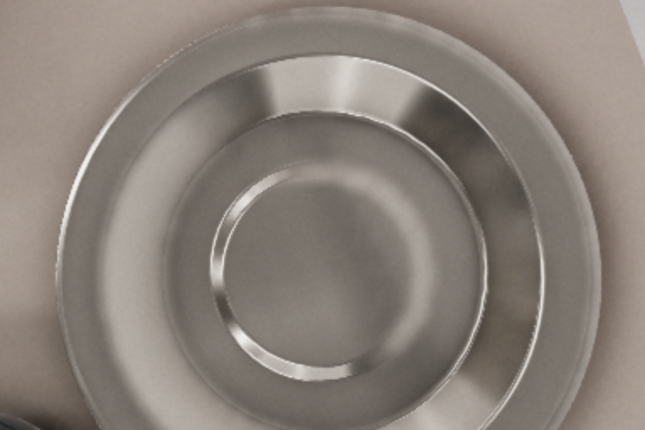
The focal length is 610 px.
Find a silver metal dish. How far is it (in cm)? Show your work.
Pixel: (401, 231)
Edge pixels: (55, 279), (600, 279)
Apparent size = 600 - 55 = 545 px
Real size ≈ 13.6 cm
Distance from the camera = focal length × real size / apparent size = 610 × 13.6 / 545 = 15.2 cm
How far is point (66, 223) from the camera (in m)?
0.16
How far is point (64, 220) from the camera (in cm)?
16.2
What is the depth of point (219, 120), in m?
0.17
